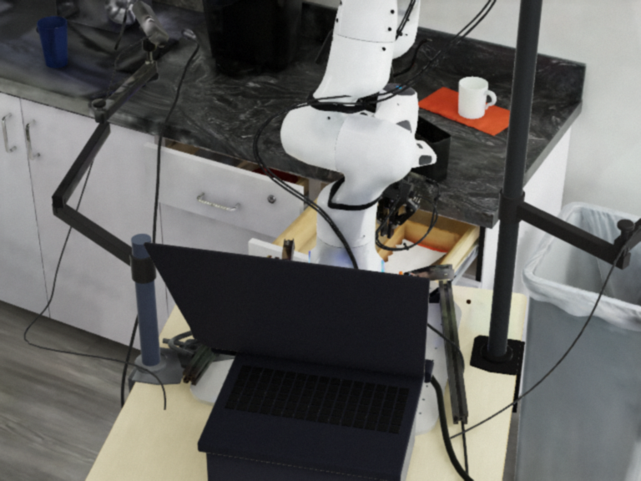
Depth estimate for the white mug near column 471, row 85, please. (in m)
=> 3.32
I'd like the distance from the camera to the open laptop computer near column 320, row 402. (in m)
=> 2.14
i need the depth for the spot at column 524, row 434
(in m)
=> 3.29
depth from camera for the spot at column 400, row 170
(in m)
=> 2.34
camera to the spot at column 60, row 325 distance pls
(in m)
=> 4.01
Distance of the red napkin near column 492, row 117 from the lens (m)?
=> 3.30
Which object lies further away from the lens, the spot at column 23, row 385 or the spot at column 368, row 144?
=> spot at column 23, row 385
